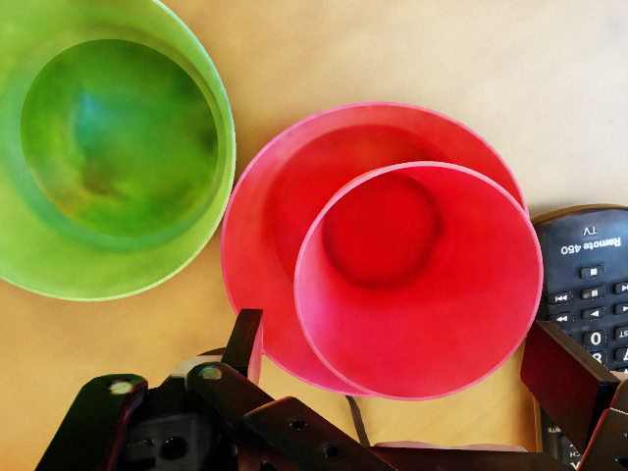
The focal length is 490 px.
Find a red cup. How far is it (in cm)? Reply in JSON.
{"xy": [401, 328], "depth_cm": 19.7}
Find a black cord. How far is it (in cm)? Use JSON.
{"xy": [358, 426], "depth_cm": 25.4}
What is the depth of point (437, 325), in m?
0.191
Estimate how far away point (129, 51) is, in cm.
21.0
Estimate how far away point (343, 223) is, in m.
0.226
